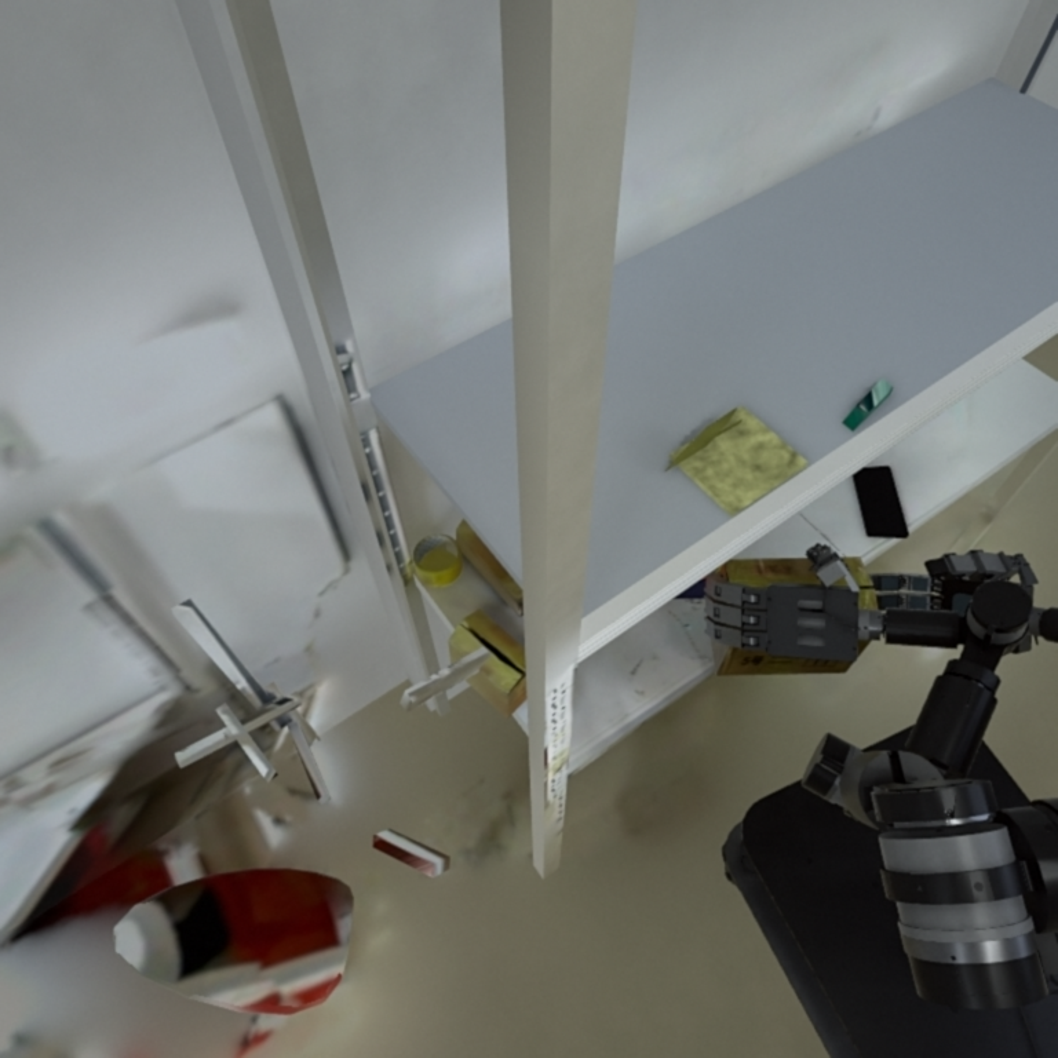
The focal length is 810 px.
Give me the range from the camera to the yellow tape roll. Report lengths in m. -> 1.55
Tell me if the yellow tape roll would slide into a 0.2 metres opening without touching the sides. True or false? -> true
